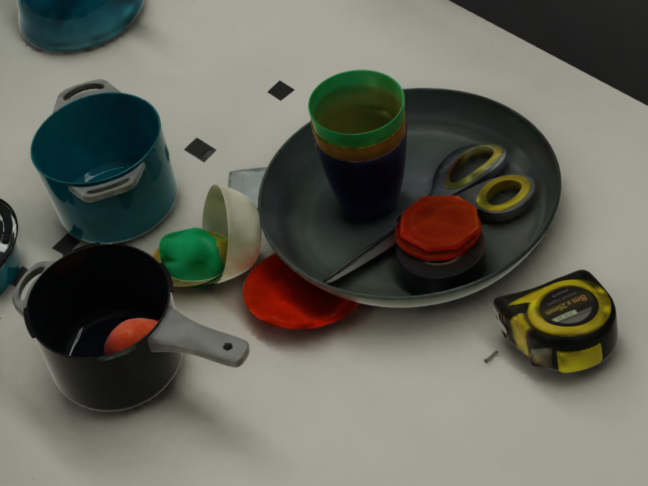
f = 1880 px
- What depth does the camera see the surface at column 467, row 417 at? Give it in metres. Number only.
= 1.4
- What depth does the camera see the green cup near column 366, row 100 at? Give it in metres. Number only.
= 1.5
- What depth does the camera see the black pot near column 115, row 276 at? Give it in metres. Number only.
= 1.5
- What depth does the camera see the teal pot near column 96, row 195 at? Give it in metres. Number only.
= 1.5
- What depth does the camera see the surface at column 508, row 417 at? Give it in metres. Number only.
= 1.4
